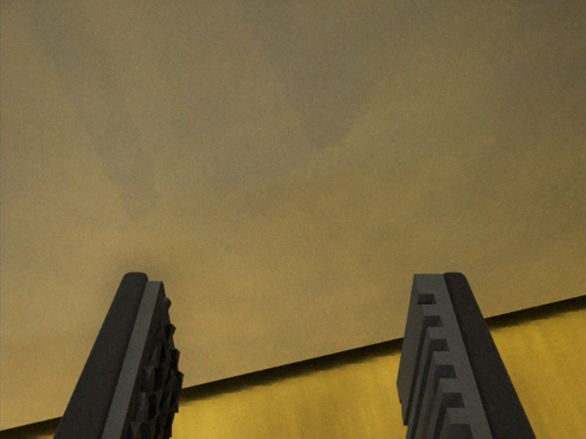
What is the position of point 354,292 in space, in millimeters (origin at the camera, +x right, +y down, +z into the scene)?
(13, 16, 126)

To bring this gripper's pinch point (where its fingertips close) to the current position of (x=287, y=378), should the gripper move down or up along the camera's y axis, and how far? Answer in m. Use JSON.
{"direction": "down", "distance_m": 0.027}

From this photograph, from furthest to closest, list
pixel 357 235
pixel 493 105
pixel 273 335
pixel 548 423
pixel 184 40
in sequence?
pixel 548 423 > pixel 273 335 > pixel 357 235 > pixel 493 105 > pixel 184 40

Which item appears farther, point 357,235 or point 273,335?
point 273,335

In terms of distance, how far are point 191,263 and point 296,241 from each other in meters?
0.019

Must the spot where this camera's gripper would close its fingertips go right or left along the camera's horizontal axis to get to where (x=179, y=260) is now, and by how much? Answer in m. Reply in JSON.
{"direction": "left", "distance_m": 0.020}

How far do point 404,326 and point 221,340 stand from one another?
0.154ft

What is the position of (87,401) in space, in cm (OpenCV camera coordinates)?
(-2.3, 2.0, 6.6)

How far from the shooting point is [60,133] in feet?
0.239

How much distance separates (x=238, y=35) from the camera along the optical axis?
6.8 cm

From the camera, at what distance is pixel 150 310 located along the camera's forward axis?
78 mm

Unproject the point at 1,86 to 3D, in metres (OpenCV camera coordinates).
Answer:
(-0.032, -0.015, 0.066)

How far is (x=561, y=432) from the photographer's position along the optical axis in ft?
0.508

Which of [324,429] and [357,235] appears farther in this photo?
[324,429]

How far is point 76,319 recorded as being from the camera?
0.356ft

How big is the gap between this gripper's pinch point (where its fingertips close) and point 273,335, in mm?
45

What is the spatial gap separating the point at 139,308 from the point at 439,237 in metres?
0.062

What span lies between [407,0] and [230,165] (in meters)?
0.033

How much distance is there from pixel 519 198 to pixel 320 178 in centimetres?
4.3

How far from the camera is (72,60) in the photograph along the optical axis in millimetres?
65

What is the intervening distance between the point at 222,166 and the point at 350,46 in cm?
2.5

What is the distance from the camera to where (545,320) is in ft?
0.570

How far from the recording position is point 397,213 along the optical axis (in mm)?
106

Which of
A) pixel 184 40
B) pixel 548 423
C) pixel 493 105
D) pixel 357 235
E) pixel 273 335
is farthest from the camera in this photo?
pixel 548 423

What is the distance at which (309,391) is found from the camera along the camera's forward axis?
0.162m

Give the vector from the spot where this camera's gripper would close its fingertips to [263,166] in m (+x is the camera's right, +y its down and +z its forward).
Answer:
(-0.005, -0.025, -0.003)
